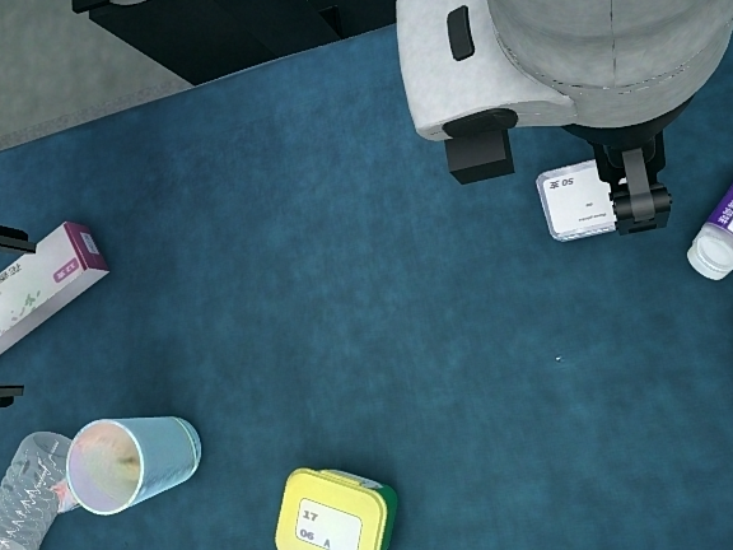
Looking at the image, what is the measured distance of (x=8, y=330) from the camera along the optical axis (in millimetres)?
751

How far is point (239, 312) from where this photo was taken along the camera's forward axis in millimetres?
700

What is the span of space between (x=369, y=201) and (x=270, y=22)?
15.27 inches

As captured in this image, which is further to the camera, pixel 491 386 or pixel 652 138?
pixel 491 386

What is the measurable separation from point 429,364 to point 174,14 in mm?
492

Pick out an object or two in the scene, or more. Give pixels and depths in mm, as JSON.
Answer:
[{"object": "light blue cup", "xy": [112, 480], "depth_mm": 661}]

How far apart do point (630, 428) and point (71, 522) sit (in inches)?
21.82

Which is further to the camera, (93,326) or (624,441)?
(93,326)

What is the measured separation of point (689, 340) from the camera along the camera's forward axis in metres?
0.566

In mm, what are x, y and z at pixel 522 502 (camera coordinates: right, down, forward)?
(129, 188, 595)

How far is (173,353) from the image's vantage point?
0.719 meters

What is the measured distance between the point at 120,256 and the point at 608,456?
513 millimetres

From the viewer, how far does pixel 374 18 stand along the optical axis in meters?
1.448

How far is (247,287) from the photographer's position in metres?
0.700

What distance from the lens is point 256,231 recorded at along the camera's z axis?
703 millimetres

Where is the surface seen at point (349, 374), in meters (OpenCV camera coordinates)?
(-0.016, 0.091, 0.656)

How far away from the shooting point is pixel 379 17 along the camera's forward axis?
1444 mm

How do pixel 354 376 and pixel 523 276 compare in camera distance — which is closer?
pixel 523 276
